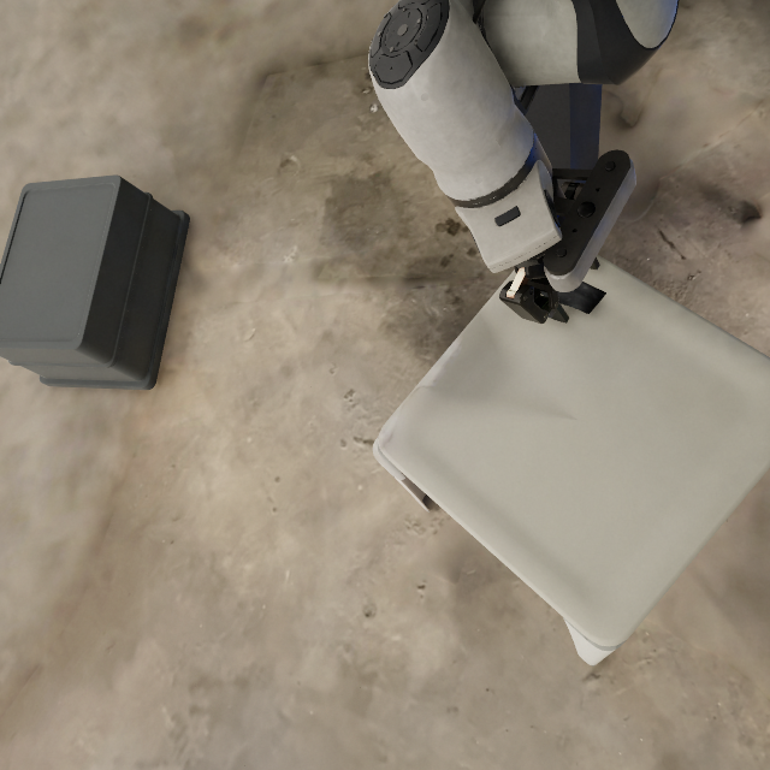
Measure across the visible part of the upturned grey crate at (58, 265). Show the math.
Physical span: about 47.6 cm
Edge pixels: (65, 387), (109, 175)
Span in the image = sqrt((109 - 65)^2 + (387 - 175)^2) = 217 px
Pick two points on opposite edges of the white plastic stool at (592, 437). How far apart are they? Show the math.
Physical span: about 32.7 cm
Edge pixels: (464, 329), (710, 537)
Span in the image = sqrt((710 - 464)^2 + (537 - 329)^2) = 322 px
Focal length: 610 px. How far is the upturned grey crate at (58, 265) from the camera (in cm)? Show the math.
Distance = focal length * physical span / span in the image = 610 * 47.6 / 217 = 133.8 cm
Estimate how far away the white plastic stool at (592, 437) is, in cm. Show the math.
Distance = focal length * physical span / span in the image = 610 * 32.7 / 322 = 61.9 cm
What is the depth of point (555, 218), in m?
0.485
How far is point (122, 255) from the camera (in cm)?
124.6
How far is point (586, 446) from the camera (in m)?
0.638
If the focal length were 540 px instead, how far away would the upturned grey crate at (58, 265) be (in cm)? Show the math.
Distance = focal length * physical span / span in the image = 540 * 47.6 / 217 = 118.5 cm
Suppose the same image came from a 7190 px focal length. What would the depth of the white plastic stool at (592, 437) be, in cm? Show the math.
Distance = focal length * physical span / span in the image = 7190 * 32.7 / 322 = 730.2 cm
